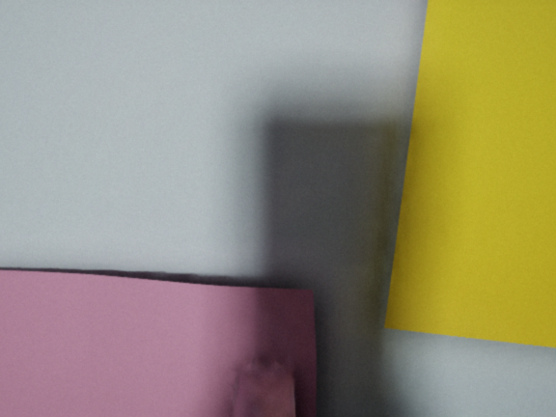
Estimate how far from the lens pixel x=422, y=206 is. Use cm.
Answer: approximately 11.8 centimeters
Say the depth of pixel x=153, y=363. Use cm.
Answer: approximately 11.5 centimeters
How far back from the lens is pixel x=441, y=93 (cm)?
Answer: approximately 11.6 centimeters
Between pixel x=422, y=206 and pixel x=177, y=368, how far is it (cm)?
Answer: approximately 4.5 centimeters
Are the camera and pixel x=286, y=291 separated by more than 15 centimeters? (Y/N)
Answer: N
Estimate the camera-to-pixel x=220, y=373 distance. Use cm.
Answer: approximately 11.0 centimeters
